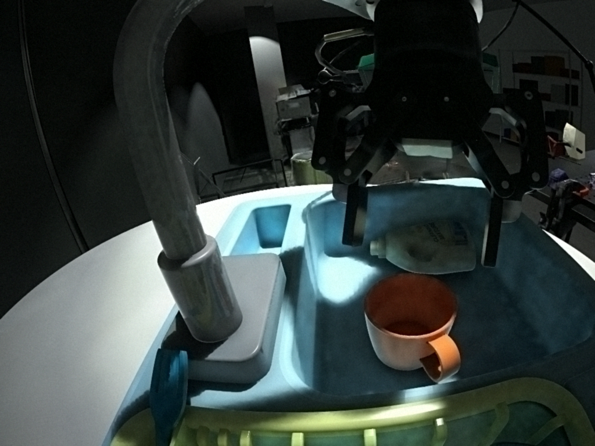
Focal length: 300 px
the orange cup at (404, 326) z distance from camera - 197mm
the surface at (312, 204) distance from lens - 274mm
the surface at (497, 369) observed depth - 145mm
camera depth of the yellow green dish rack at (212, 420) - 91mm
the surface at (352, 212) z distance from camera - 177mm
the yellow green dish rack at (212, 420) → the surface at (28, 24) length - 1325mm
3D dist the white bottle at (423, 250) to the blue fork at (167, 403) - 228mm
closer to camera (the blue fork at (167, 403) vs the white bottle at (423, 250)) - the blue fork
